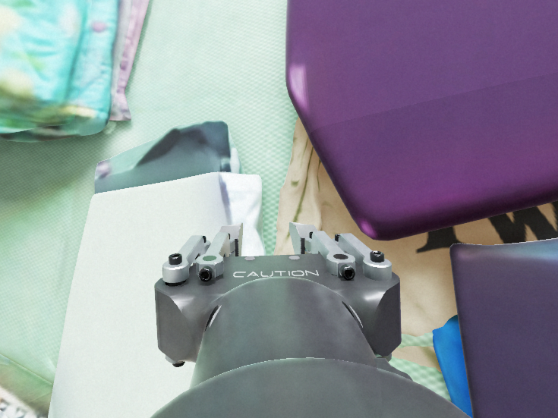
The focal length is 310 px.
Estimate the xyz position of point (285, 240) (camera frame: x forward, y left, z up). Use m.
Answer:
(0.312, -0.002, -0.024)

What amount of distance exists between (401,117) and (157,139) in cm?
29.1

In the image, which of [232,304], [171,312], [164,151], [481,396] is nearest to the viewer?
[232,304]

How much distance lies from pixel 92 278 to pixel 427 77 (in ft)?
1.446

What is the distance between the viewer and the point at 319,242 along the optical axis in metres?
0.151

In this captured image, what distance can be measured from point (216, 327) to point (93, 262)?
39.5cm

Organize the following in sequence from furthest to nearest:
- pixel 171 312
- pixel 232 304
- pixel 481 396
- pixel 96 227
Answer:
pixel 96 227 → pixel 481 396 → pixel 171 312 → pixel 232 304

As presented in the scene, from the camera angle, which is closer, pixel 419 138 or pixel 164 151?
pixel 419 138

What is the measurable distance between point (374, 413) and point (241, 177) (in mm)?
298

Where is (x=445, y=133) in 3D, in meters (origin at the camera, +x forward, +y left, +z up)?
(0.241, -0.122, 0.062)

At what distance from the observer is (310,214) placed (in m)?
0.313

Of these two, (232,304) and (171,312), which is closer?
(232,304)

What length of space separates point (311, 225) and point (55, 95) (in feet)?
1.258

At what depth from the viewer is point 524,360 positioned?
23.2 cm

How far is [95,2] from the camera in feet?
1.267

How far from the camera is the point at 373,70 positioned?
263mm

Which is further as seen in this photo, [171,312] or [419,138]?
[419,138]

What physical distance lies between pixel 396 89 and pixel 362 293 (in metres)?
0.200

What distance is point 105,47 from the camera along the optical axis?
39.2cm

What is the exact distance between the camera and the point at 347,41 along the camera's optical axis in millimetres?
277

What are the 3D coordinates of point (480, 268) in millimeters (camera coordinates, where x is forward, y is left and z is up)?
(251, -141, -36)

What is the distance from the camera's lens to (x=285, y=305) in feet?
0.268

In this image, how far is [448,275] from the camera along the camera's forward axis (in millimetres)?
287
